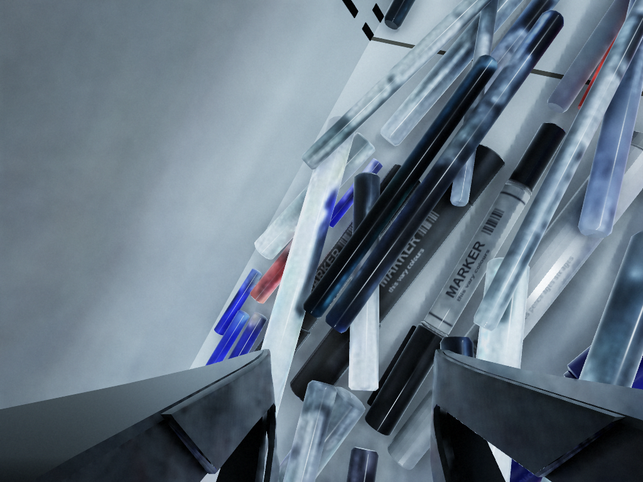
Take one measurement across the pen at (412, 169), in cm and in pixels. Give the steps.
Real size ≈ 12.3 cm
Endpoints: (310, 313), (492, 57)
Apparent size = sqrt((492 - 310)^2 + (313 - 57)^2) = 314 px
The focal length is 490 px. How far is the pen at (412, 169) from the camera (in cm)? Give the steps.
Depth = focal length * real size / apparent size = 490 * 12.3 / 314 = 19.2 cm
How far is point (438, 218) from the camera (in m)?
0.20
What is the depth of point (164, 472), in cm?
4.1
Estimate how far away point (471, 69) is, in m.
0.20
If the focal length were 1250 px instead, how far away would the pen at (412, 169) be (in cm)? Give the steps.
Depth = focal length * real size / apparent size = 1250 * 12.3 / 314 = 49.0 cm
